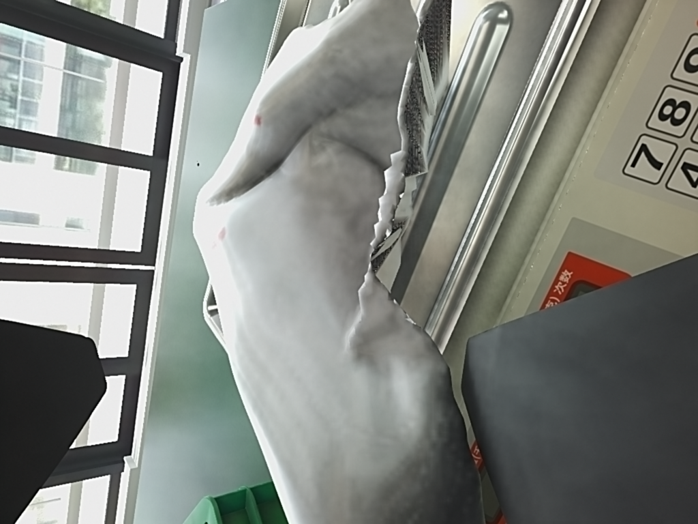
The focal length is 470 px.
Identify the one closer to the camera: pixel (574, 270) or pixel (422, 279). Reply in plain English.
Between pixel (574, 270) and pixel (422, 279), the lens is nearest to pixel (574, 270).
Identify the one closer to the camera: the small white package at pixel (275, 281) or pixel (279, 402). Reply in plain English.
Between the small white package at pixel (275, 281) and pixel (279, 402), the lens is nearest to pixel (279, 402).
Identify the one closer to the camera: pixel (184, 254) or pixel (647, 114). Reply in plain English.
Between pixel (184, 254) and pixel (647, 114), the lens is nearest to pixel (647, 114).
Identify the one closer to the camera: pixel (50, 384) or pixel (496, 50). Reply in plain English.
Between pixel (50, 384) and pixel (496, 50), the lens is nearest to pixel (50, 384).
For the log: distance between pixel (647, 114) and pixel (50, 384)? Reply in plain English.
The actual distance between pixel (647, 114) and pixel (50, 384) is close to 194 millimeters.
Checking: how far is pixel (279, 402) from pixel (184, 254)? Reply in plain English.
Going straight from pixel (279, 402) to pixel (184, 254) covers 640 millimeters.
